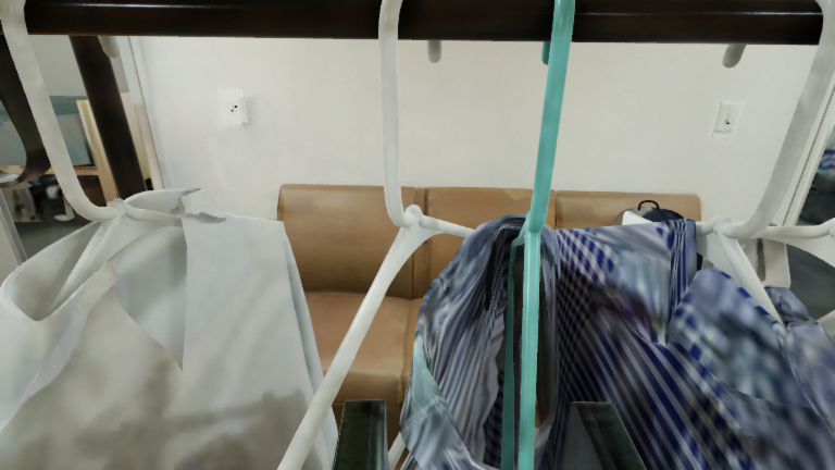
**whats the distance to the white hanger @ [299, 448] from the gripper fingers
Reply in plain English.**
The white hanger @ [299, 448] lies roughly 83 mm from the fingertips.

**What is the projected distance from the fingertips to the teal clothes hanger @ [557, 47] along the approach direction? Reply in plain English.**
Along where the gripper points, the separation between its tips and the teal clothes hanger @ [557, 47] is 102 mm.

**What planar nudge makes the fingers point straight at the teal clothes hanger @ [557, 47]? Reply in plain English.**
The alignment correction needed for the teal clothes hanger @ [557, 47] in the gripper frame is 37 mm to the right and 70 mm up.

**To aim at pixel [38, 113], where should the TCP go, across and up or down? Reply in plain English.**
To face pixel [38, 113] head-on, the hand should translate 156 mm to the left and 46 mm up.

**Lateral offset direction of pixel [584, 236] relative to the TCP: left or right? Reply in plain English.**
To center on pixel [584, 236], the arm must translate right.

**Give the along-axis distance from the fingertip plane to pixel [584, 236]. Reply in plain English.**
Pixel [584, 236] lies ahead of the gripper tips, along the gripper axis, by 252 mm.

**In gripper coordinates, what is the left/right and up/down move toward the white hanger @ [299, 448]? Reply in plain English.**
To line the gripper up with the white hanger @ [299, 448] in its own frame, it should move 50 mm to the left and 52 mm down.

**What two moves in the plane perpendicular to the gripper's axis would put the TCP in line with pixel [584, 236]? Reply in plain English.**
Aligning the claw with pixel [584, 236] in the gripper frame takes 119 mm to the right and 66 mm down.

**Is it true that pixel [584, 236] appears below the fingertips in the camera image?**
No.

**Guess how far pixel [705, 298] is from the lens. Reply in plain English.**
The image puts pixel [705, 298] at a depth of 199 mm.

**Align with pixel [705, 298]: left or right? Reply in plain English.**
In this image, pixel [705, 298] sits on the gripper's right.

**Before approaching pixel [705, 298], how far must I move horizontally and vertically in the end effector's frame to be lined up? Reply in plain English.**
To line the gripper up with pixel [705, 298] in its own frame, it should move 119 mm to the right and 35 mm down.

